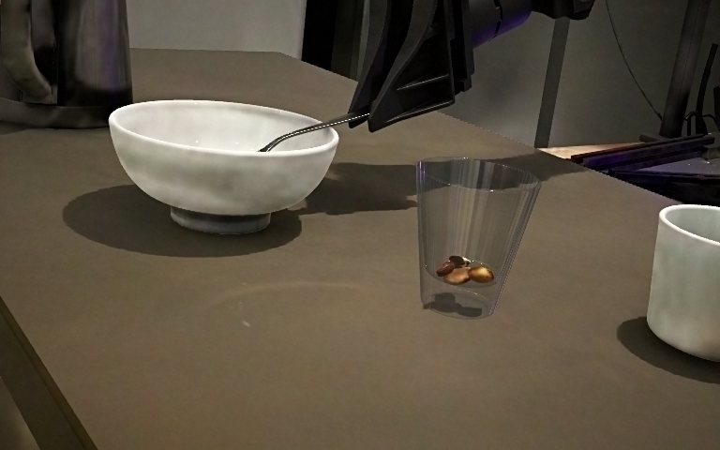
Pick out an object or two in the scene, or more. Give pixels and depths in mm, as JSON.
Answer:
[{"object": "silver spoon", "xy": [360, 112], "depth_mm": 727}, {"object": "white bowl", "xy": [247, 183], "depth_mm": 618}, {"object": "clear glass", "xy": [493, 215], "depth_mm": 538}]

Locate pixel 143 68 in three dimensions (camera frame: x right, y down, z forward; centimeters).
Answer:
(-28.9, -20.9, 125.9)

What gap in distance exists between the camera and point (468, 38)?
0.746m

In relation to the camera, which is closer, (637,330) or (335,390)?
(335,390)

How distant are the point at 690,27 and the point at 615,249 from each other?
0.791 metres

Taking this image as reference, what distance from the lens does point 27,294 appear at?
53.5 centimetres

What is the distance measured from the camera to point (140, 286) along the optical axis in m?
0.565

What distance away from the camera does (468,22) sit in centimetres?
74.1

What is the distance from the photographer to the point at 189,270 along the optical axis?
0.598 metres

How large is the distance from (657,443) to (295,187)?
29.6 centimetres

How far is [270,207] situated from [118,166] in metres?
0.216

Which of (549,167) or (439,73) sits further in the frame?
(549,167)

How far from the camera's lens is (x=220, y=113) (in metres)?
0.752

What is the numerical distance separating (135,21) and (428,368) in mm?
1722

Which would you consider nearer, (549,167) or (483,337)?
(483,337)

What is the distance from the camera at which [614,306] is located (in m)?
0.625

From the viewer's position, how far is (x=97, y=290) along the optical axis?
553 mm

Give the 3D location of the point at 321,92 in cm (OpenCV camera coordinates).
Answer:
(-5.1, -17.5, 124.5)
